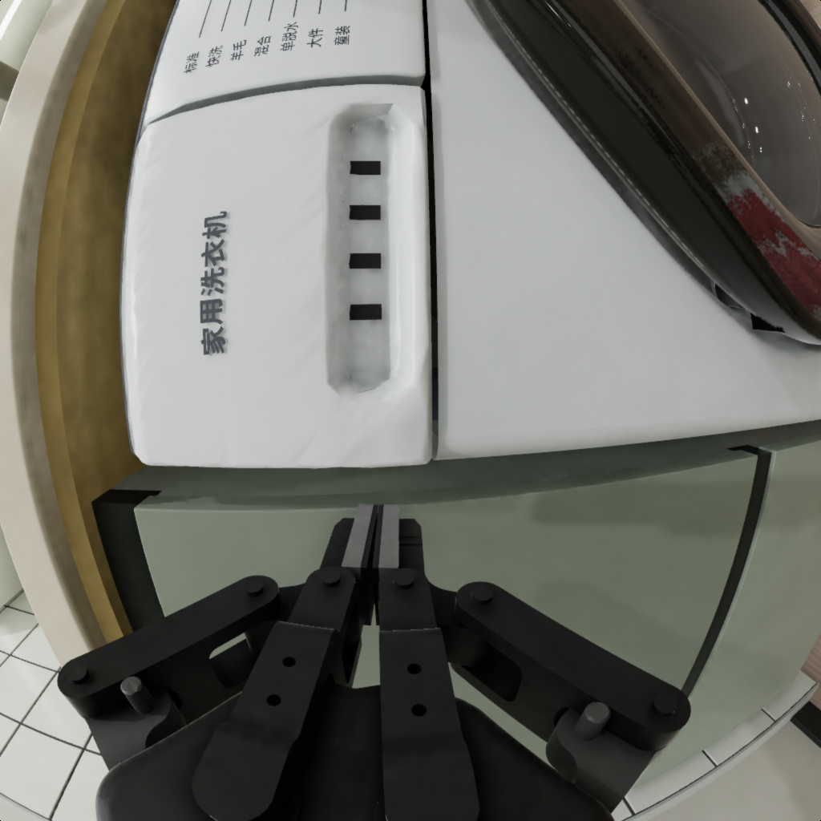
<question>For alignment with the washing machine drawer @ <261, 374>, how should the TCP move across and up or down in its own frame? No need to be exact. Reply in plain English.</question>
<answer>I'd say 2 in left and 2 in up.</answer>
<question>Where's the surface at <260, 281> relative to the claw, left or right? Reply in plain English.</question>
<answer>Hmm, left.</answer>
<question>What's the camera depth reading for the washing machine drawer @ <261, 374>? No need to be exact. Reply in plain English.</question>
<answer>About 6 in.</answer>
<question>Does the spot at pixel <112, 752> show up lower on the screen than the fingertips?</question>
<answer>Yes.</answer>
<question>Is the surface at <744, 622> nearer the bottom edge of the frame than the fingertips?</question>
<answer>Yes.</answer>
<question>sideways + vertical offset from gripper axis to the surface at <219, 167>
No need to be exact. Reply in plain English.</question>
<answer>You'd go 3 in left and 5 in up.</answer>
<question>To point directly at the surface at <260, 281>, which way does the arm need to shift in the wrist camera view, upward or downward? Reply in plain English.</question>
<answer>Up, in its own frame.</answer>
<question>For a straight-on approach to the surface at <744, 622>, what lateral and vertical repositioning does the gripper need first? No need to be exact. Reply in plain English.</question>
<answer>Translate 12 in right and 7 in down.</answer>
